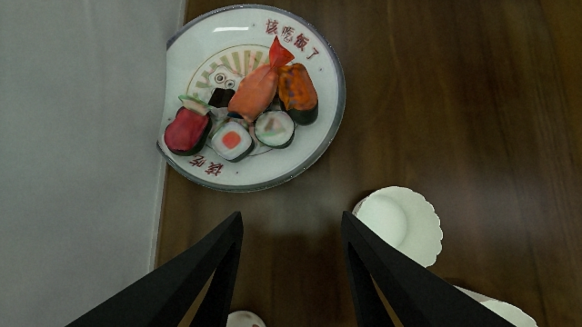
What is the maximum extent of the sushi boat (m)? 0.053 m.
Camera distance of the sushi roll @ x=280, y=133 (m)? The sushi roll @ x=280, y=133 sits about 0.187 m away.
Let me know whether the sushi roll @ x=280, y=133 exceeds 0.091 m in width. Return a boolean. False
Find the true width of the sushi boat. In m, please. My estimate is 0.032 m.
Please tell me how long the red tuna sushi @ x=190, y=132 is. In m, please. Roughly 0.053 m.
